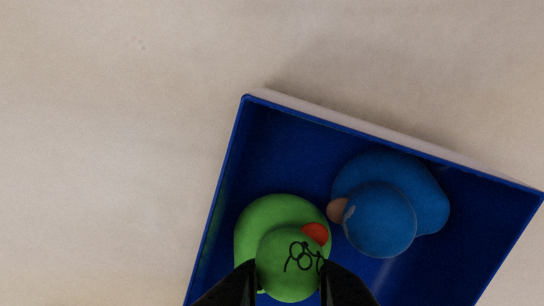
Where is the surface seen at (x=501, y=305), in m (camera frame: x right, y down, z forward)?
(0.129, 0.086, 0.156)

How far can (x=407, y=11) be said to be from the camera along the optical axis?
11.5 centimetres

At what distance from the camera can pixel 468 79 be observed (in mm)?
121

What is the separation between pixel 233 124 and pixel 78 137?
0.316ft

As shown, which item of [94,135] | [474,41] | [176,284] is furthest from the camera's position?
[176,284]

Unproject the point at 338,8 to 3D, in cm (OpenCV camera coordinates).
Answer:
(2.7, -6.0, 11.6)

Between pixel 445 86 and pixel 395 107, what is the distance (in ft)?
0.07

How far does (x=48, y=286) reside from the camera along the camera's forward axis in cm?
16.6

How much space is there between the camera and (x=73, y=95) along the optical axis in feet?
0.43

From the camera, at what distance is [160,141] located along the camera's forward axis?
137 mm

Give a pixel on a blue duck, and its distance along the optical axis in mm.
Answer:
(393, 202), 97 mm

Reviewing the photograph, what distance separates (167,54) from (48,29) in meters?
0.05

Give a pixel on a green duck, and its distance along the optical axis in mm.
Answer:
[299, 230], 109 mm

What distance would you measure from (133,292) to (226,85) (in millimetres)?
128

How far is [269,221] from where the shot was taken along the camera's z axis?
0.390 ft

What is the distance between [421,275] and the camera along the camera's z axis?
0.13m

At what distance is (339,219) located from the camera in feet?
0.36

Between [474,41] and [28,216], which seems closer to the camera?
[474,41]

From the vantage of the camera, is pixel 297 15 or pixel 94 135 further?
pixel 94 135
